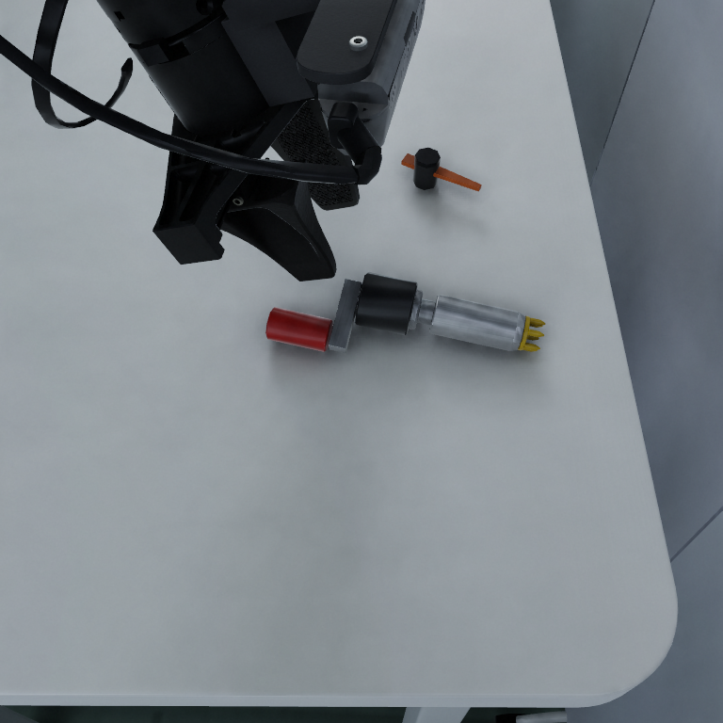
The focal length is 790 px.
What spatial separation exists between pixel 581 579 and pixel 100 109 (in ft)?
0.883

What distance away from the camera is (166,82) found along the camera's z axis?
305mm

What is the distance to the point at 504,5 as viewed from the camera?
1.902 ft

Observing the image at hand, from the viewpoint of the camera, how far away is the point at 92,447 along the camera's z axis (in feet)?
1.254

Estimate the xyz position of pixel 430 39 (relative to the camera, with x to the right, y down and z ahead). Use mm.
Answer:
(49, -228, 558)

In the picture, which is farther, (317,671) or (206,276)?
(206,276)

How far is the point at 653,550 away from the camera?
1.163 feet

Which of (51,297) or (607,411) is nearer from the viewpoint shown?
(607,411)

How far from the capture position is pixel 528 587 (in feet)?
1.132

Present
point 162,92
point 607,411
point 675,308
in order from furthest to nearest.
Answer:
point 675,308, point 607,411, point 162,92

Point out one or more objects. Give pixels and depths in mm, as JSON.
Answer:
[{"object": "orange-handled black cylinder", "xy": [426, 168], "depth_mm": 459}]

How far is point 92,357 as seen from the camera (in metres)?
0.411

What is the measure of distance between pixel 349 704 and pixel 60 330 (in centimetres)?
24.0

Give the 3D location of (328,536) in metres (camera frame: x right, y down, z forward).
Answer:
(-0.015, 0.079, 0.358)

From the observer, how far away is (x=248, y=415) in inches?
15.43

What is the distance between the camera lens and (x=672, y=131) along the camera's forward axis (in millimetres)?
621

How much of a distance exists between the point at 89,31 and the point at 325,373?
337mm

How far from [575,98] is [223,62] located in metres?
0.701
